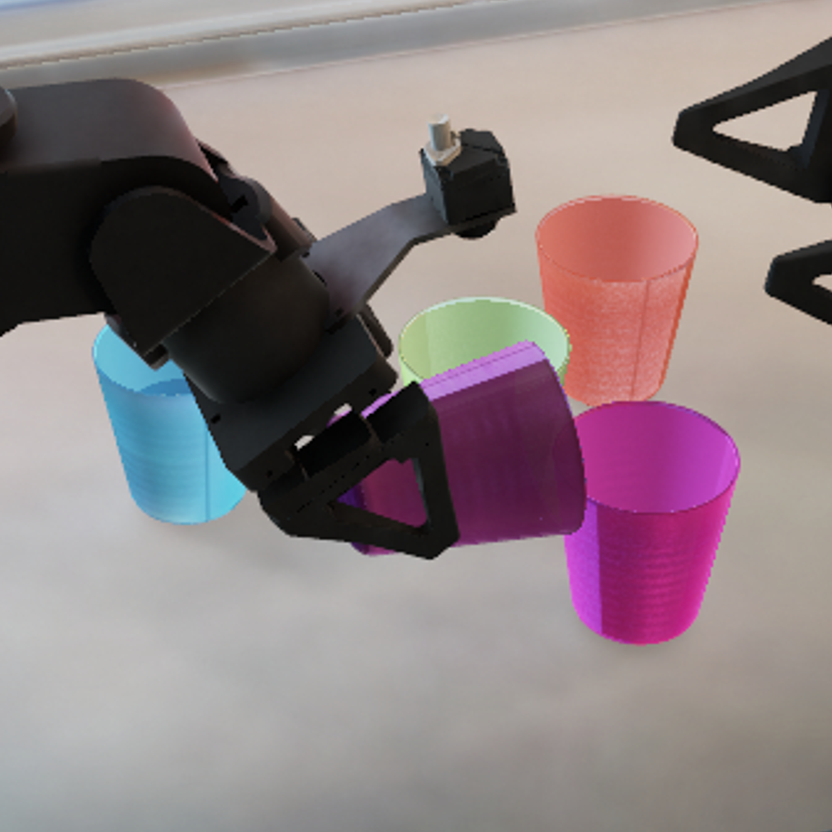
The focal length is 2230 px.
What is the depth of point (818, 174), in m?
0.87
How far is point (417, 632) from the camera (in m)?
0.94
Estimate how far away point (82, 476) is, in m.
1.04
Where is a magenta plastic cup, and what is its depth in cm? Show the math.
Location: (640, 481)
Edge pixels: (640, 645), (660, 401)
Size in pixels = sqrt((660 - 640)^2 + (645 - 401)^2) = 245 px
True size: about 10.2 cm
Distance from the camera = focal length * true size / size in pixels = 2230 * 10.2 / 245 = 92.8 cm
